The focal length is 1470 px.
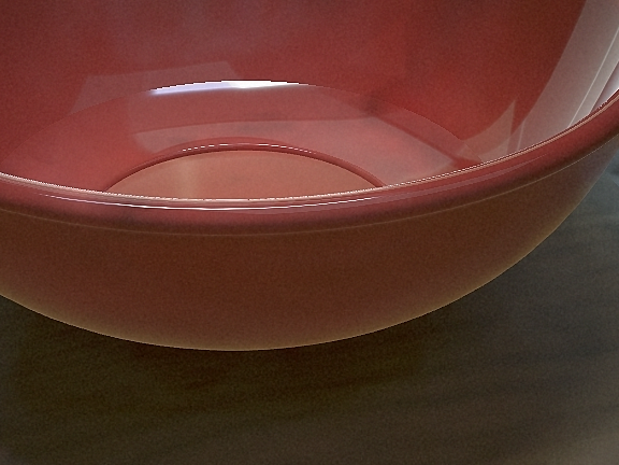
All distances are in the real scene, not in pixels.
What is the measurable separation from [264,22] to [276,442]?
0.13 m

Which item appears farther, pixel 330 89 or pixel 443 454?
pixel 330 89

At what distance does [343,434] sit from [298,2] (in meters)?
0.13

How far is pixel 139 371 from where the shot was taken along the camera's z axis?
10.73 inches

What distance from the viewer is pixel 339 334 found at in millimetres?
248

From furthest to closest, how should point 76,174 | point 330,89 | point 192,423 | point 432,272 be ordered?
point 330,89 → point 76,174 → point 192,423 → point 432,272

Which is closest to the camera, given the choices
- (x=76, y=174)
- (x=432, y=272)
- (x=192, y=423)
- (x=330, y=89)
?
(x=432, y=272)

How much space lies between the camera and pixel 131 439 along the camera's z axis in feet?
0.84

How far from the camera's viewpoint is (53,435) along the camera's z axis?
25.7cm

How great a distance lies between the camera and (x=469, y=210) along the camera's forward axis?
0.23m

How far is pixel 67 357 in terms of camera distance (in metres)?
0.28

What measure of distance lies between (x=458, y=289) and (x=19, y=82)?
12.8 centimetres

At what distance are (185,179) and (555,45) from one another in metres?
0.09

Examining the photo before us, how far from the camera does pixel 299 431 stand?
0.849 feet

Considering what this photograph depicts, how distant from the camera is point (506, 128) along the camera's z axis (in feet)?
1.04

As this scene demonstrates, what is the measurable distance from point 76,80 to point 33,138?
20mm

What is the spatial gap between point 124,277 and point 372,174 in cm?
11.0

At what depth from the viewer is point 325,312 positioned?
0.24m

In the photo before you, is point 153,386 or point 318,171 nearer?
point 153,386

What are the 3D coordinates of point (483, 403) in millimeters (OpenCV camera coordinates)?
(31, 31, 266)

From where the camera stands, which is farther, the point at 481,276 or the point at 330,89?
the point at 330,89

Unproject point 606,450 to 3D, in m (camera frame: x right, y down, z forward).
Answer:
(0.051, 0.038, 0.255)

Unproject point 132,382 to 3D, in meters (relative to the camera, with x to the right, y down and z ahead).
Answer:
(-0.032, 0.027, 0.270)
